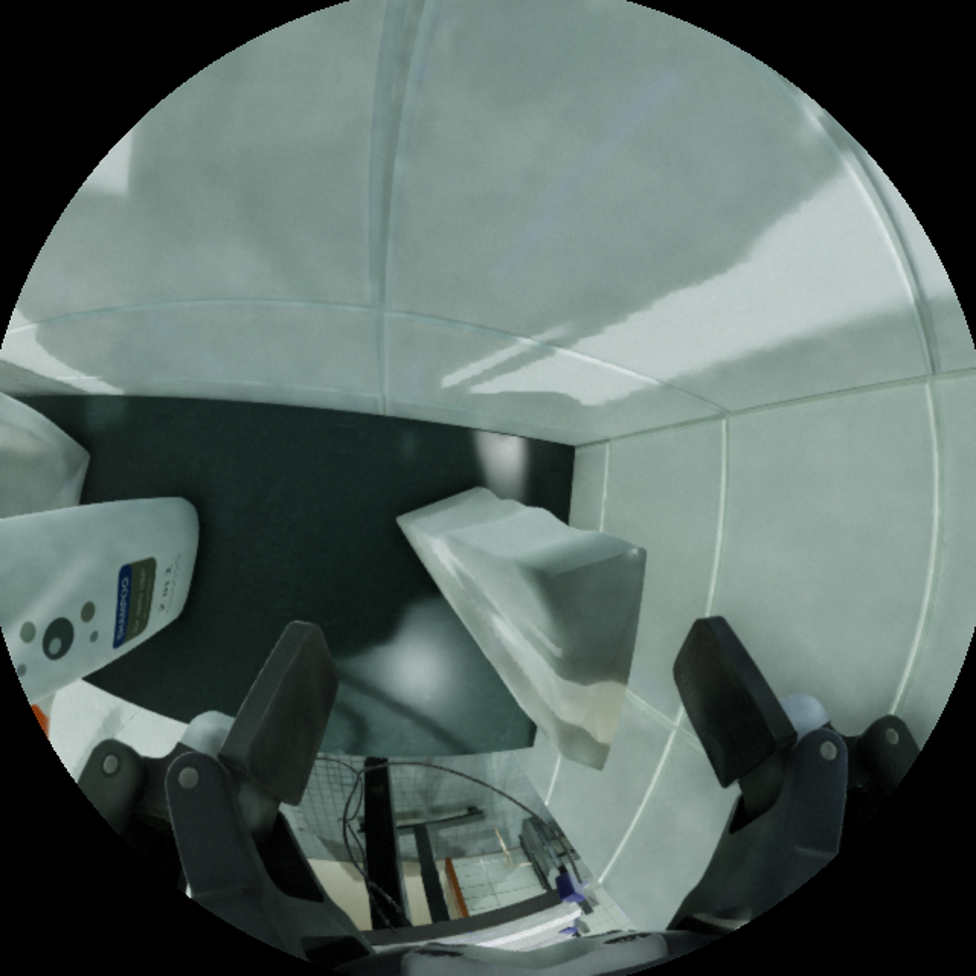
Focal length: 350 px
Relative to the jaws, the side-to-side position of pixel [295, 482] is 10.3 centimeters left.
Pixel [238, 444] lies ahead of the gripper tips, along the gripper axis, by 8.4 centimeters.
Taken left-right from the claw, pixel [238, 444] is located 13.6 centimeters left.
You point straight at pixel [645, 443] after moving 6.5 centimeters right and 2.7 centimeters up.
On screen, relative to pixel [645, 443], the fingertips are lower.
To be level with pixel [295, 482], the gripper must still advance 8.5 centimeters.
